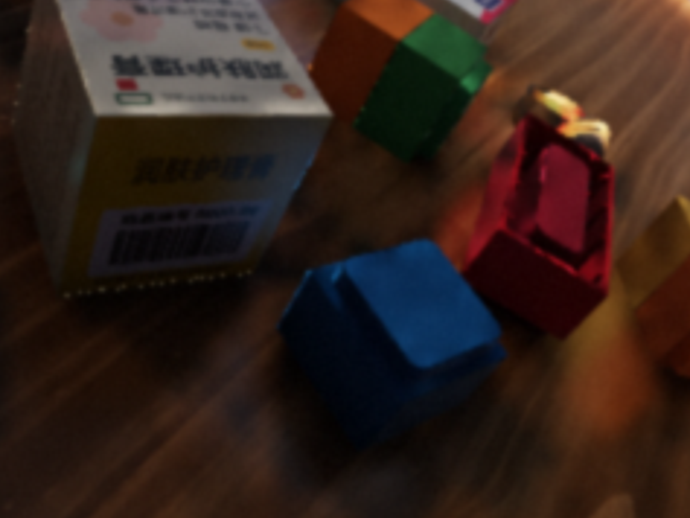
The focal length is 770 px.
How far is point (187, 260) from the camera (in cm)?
15.0
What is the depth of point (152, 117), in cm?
11.4
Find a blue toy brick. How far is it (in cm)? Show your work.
Location: (403, 312)
Opposite edges: (314, 384), (467, 282)
Size in the image = √((467 - 314)² + (384 - 282)²) = 184 px
True size ≈ 3.7 cm
Distance = focal length · true size / size in the image = 770 · 3.7 / 184 = 15.5 cm
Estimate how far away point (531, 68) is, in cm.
29.9
